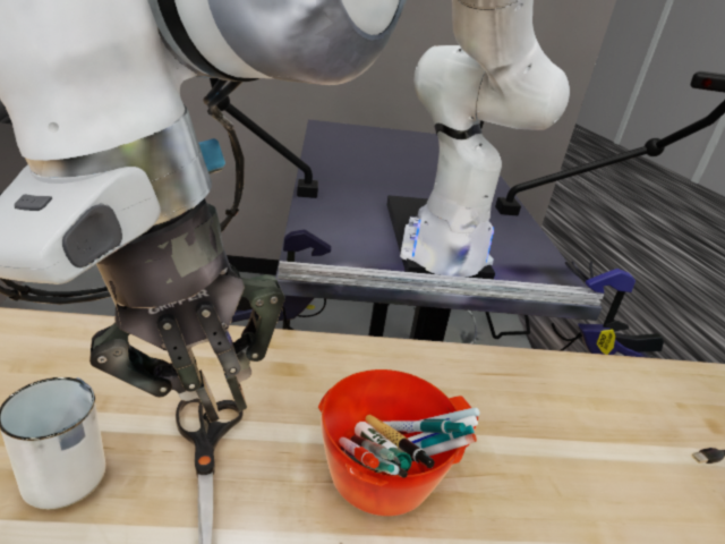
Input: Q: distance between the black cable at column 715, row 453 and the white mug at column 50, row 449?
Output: 700 mm.
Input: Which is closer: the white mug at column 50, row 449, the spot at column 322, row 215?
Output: The white mug at column 50, row 449.
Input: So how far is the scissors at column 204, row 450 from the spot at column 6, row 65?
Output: 405 mm.
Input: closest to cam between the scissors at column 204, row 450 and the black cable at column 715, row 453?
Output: The scissors.
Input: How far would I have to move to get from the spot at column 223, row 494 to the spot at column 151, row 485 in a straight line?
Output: 70 mm.
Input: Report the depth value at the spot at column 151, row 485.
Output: 507 mm.
